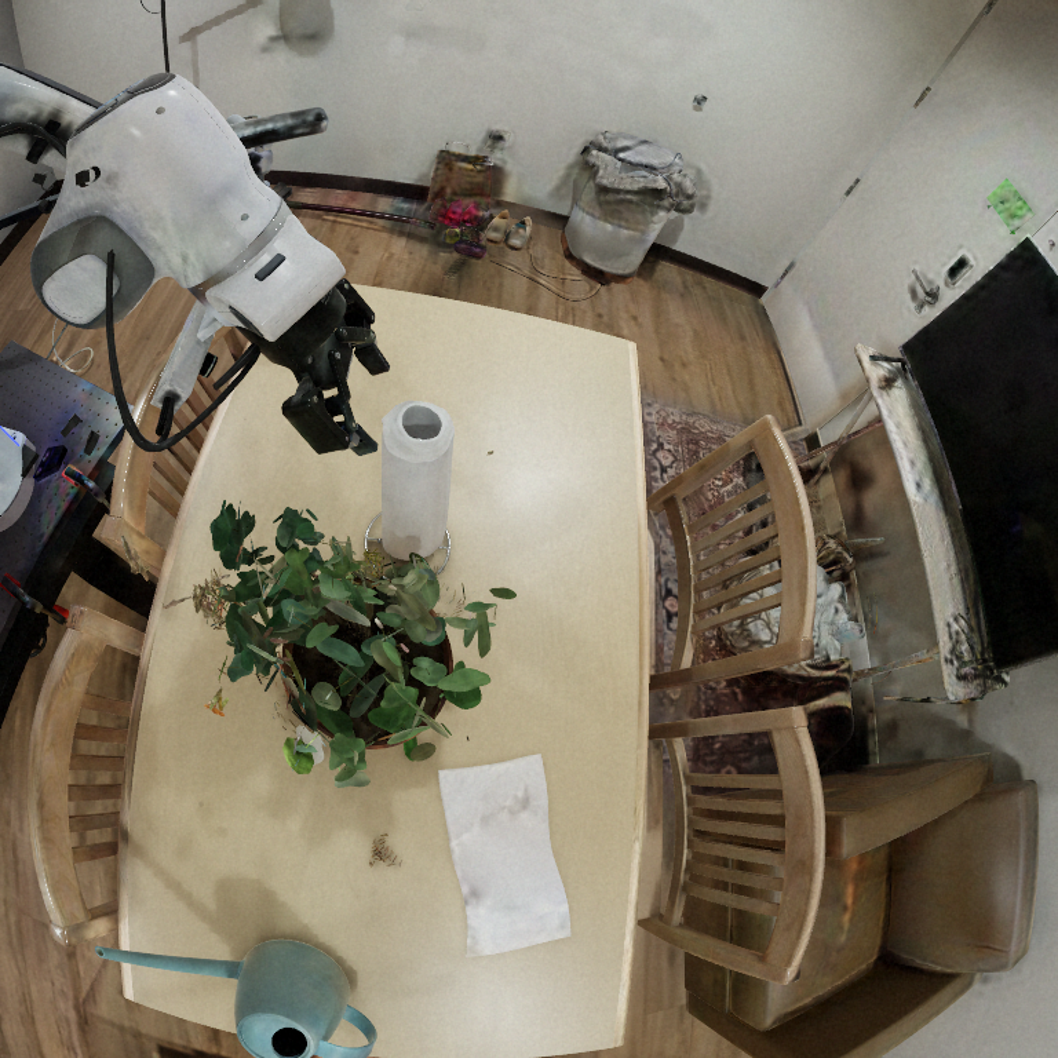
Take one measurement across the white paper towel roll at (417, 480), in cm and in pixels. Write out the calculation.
Actual span ≈ 7.6 cm
Endpoints: (381, 480), (450, 480)
Apparent span = 450 - 381 = 69 px
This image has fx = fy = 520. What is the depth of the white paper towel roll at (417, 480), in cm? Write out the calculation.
Distance = focal length * actual span / apparent span = 520 * 7.6 / 69 = 57.3 cm
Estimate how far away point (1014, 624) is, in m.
0.890
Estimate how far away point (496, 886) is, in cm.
58.1
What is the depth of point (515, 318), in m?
0.975
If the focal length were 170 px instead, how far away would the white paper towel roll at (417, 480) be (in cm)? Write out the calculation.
Distance = focal length * actual span / apparent span = 170 * 7.6 / 69 = 18.7 cm
